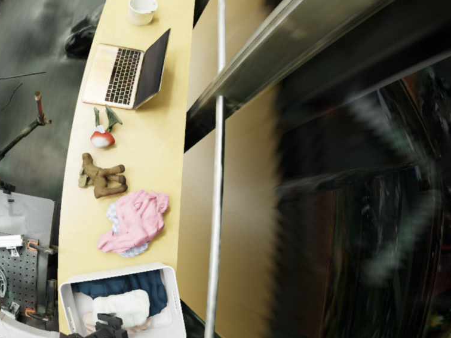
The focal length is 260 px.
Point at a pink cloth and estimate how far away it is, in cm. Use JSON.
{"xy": [141, 215], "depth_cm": 89.1}
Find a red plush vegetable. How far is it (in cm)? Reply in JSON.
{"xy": [98, 136], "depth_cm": 89.0}
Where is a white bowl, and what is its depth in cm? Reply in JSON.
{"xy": [135, 3], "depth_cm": 102.5}
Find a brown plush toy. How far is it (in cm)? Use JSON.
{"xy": [97, 173], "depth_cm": 87.8}
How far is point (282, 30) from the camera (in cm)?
55.6
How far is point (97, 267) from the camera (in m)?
0.902
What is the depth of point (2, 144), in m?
1.458
